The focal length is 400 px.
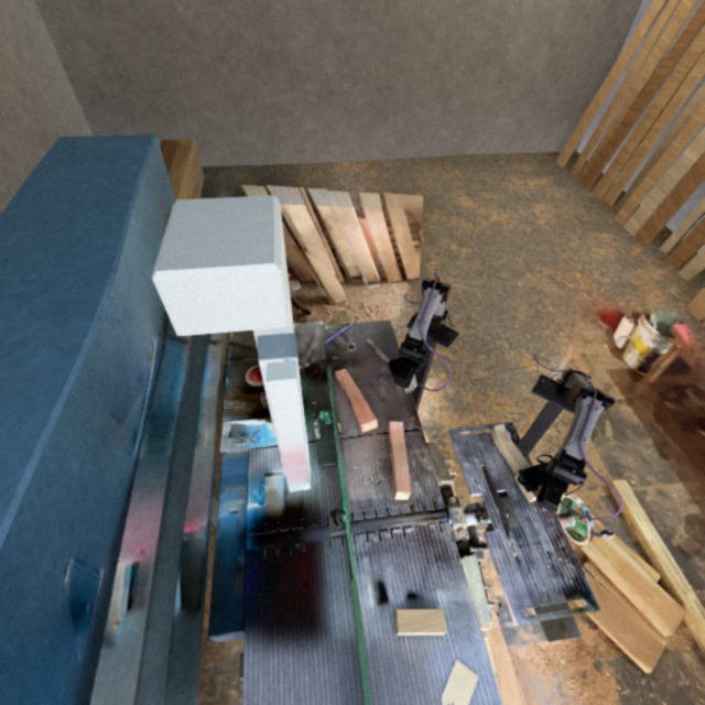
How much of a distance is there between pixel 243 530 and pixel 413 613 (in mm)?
550

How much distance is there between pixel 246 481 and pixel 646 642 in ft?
6.380

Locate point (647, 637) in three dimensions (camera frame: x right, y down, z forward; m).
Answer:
(1.336, 1.291, 1.809)

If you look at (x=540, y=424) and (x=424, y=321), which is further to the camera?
(x=540, y=424)

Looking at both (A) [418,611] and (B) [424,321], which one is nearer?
(A) [418,611]

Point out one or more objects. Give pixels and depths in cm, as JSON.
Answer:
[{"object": "long pale wood plank", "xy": [639, 524], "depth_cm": 209.4}, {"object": "wooden block", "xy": [419, 618], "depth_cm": 103.9}, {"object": "round handwheel", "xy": [584, 531], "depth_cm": 144.9}, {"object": "reddish orange wood block", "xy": [366, 423], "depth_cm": 141.4}]

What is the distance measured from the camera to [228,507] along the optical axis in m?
1.286

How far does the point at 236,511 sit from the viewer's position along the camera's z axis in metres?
1.278

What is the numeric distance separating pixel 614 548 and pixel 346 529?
167.1 centimetres

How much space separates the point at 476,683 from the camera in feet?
3.247

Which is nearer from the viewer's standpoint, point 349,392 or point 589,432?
point 589,432

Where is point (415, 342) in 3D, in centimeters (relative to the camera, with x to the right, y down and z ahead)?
(21.1, -3.5, 132.9)

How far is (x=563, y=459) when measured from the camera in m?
1.076

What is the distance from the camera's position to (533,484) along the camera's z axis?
3.994 ft

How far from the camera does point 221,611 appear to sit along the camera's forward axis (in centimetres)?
109.4

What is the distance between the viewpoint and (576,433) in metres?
1.092

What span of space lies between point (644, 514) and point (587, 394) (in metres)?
1.544

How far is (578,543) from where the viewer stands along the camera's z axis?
58.32 inches
